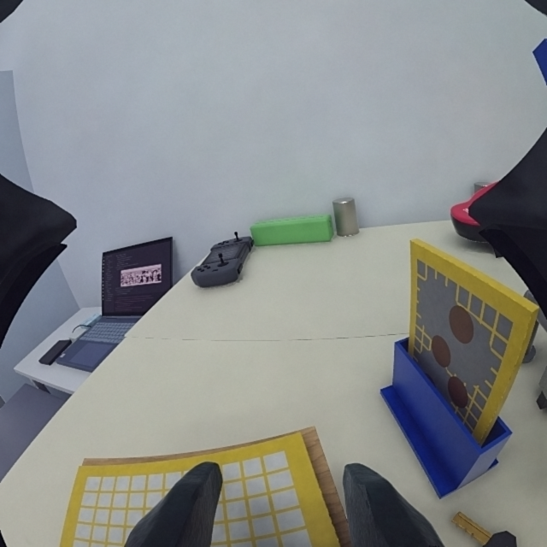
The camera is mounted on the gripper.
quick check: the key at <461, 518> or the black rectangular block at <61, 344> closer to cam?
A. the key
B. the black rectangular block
A
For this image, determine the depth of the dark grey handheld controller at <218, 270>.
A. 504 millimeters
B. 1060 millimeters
A
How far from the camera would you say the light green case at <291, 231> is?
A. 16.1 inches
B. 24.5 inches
B
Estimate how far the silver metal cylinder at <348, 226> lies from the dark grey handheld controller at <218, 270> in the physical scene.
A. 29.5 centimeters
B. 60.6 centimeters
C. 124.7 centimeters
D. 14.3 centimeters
A
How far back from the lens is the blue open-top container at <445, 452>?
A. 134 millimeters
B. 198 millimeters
A
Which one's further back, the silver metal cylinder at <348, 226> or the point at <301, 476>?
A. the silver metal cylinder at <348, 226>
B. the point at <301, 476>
A
